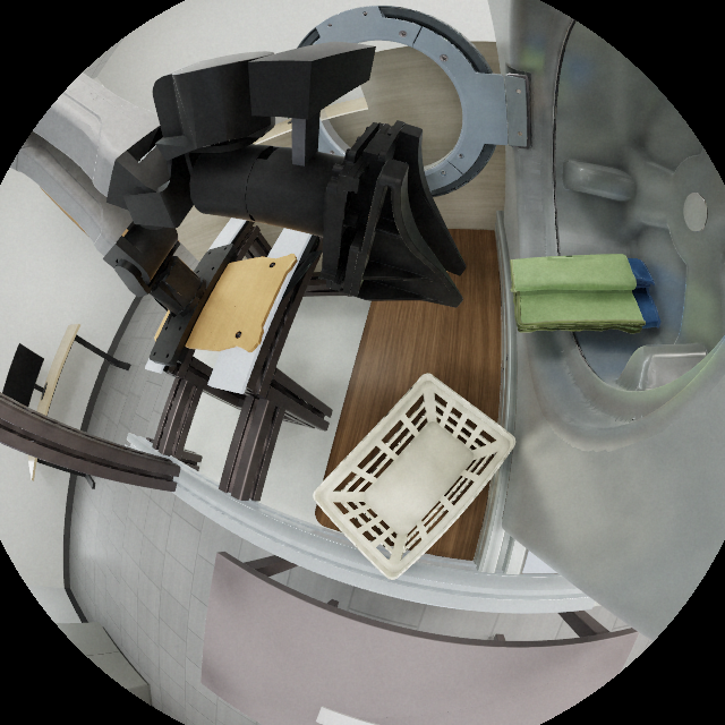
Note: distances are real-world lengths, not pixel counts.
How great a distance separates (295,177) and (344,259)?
6.8 cm

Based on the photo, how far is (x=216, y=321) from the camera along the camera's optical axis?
304 millimetres

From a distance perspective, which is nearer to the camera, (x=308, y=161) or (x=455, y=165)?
(x=308, y=161)

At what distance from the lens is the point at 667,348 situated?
85mm

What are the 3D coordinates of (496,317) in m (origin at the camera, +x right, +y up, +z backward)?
(0.161, 0.054, -0.304)

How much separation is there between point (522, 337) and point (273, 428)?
28.5 centimetres

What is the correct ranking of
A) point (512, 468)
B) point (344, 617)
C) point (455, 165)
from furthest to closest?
point (344, 617)
point (455, 165)
point (512, 468)

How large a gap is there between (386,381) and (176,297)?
0.286m

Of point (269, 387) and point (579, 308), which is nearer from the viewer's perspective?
point (579, 308)

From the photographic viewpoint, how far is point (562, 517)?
0.080 meters

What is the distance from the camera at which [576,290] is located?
0.524 feet

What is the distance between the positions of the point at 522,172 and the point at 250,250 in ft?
1.544

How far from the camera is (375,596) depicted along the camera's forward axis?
852 mm

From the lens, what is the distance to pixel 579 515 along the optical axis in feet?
0.217

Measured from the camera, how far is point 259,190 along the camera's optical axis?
0.443 feet

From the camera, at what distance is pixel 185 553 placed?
3.735 ft

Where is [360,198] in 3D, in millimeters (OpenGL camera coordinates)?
(-1, 90, -135)

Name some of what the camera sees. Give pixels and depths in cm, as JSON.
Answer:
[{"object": "green cloth", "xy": [566, 304], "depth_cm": 15.9}, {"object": "cream plastic basket", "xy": [423, 463], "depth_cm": 25.9}]
